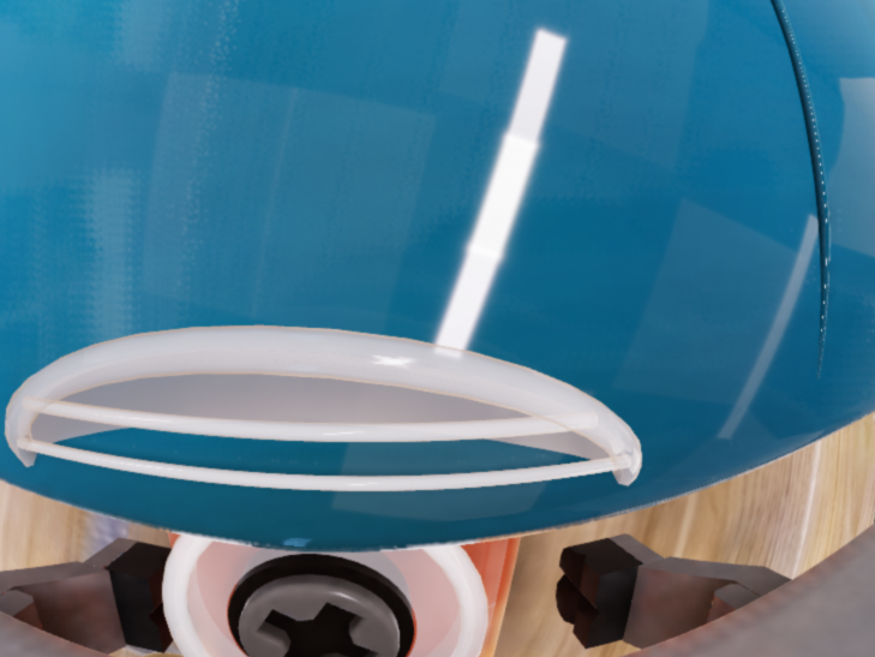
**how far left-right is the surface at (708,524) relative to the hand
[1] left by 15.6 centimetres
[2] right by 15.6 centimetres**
2

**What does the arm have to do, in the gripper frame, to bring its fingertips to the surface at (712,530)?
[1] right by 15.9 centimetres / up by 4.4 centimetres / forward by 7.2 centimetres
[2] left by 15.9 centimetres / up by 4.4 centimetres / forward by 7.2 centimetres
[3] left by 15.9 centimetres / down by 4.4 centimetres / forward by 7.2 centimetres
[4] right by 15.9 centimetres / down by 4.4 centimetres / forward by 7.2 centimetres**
4

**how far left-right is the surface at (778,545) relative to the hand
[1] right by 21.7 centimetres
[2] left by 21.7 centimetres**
1

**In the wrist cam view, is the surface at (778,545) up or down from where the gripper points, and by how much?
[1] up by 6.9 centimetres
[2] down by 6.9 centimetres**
2

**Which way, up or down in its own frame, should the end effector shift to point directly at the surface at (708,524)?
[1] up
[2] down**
2

